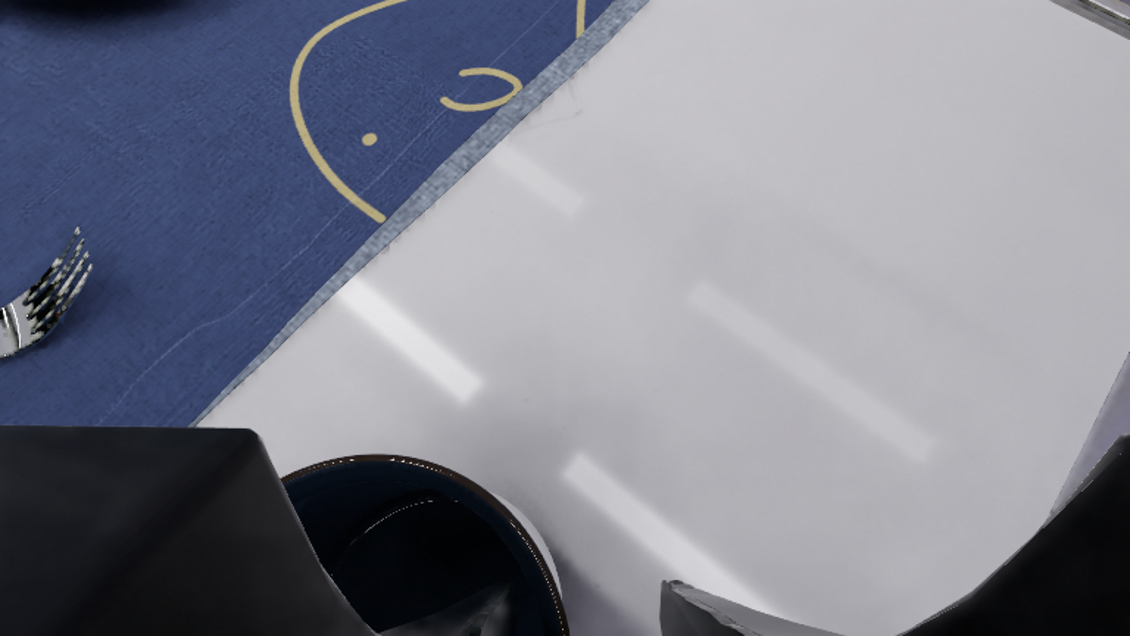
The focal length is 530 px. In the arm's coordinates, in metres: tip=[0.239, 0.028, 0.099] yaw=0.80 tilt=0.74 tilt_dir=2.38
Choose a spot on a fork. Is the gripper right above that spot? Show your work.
Fork: pixel (11, 327)
Spot straight below the gripper: (581, 545)
Gap right in the picture ≈ -0.231 m
Gap up in the picture ≈ 0.081 m
Picture right, in the arm's axes = (cos(yaw), sin(yaw)) = (cos(0.80), sin(0.80)) = (0.697, 0.717)
Picture up, in the arm's axes = (-sin(yaw), cos(yaw)) = (-0.717, 0.697)
Move = gap right × picture right + gap up × picture up = -0.231 × (0.697, 0.717) + 0.081 × (-0.717, 0.697) = (-0.219, -0.109) m
New position = tip + move = (0.239, 0.028) + (-0.219, -0.109) = (0.020, -0.081) m
Distance to move = √((-0.219)² + (-0.109)²) = 0.245 m
Lined up (within 0.02 m)? 0.245 ≥ 0.02, so no
